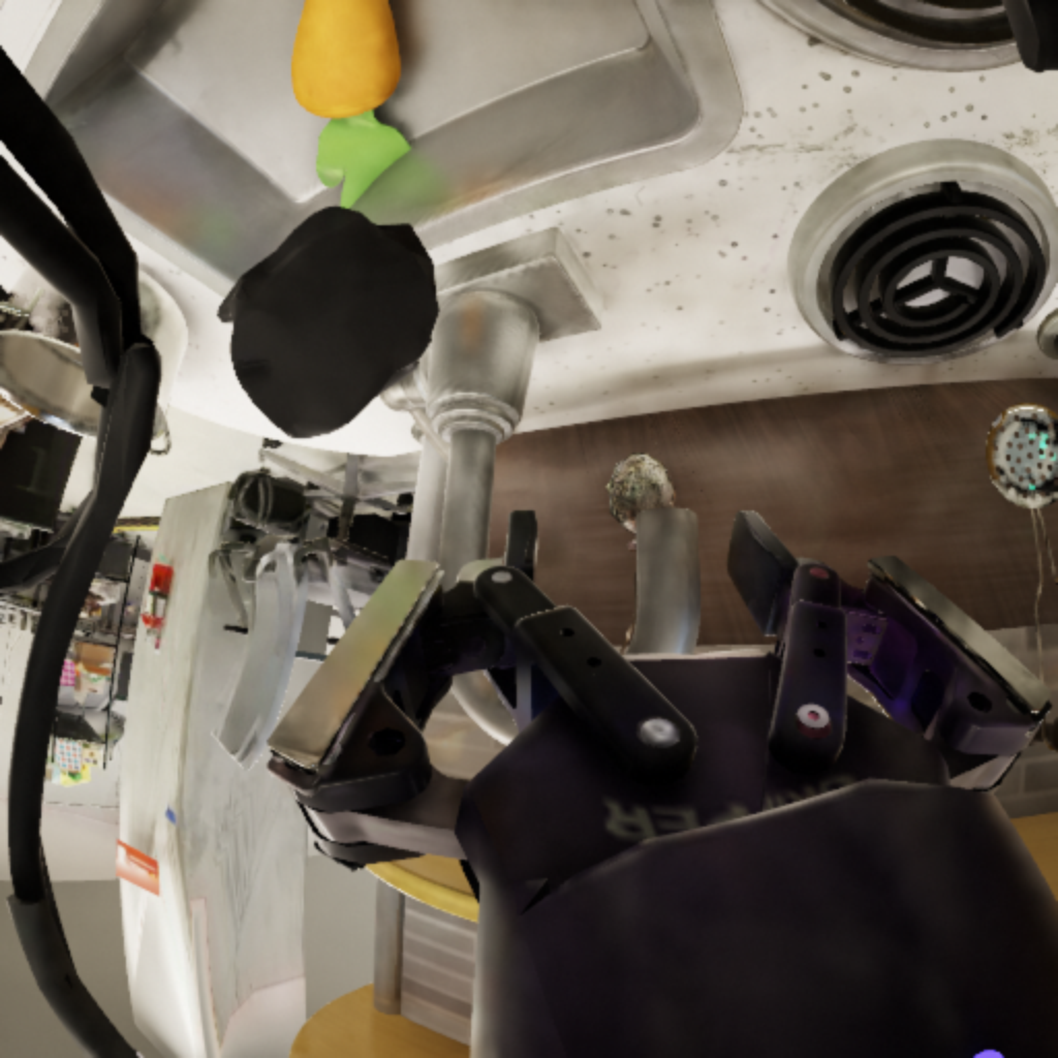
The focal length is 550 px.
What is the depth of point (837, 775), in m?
0.068
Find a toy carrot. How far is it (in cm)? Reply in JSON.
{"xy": [352, 83], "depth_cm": 15.2}
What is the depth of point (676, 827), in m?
0.064
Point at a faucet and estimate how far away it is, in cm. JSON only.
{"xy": [672, 552], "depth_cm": 14.7}
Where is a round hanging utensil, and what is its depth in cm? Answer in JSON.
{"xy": [1011, 424], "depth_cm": 17.4}
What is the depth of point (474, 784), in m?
0.074
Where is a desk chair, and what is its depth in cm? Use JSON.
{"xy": [253, 720], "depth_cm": 127.3}
